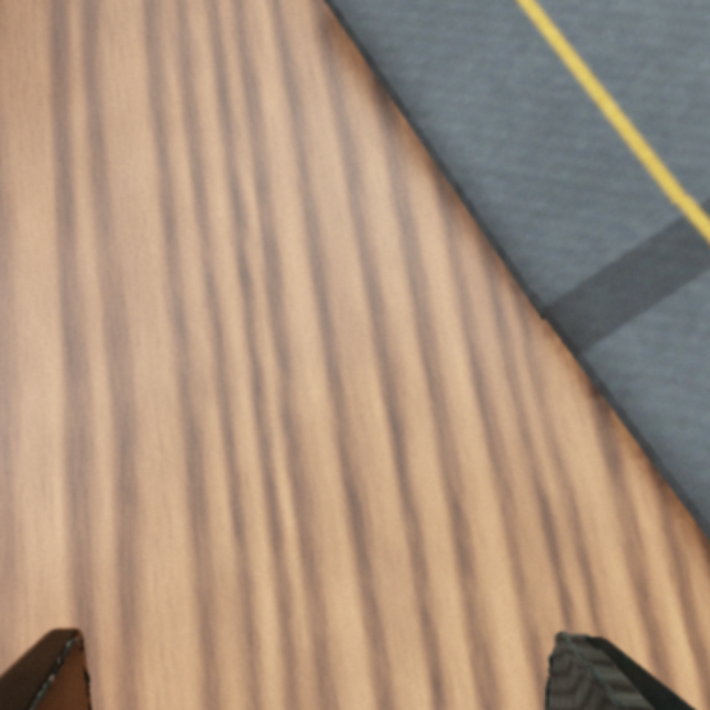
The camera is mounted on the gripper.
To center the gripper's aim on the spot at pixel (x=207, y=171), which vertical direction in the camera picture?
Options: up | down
up
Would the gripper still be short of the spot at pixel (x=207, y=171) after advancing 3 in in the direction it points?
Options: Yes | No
Yes
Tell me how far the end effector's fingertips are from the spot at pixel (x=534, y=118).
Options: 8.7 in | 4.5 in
4.5 in
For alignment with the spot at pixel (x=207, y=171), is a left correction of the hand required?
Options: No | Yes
Yes
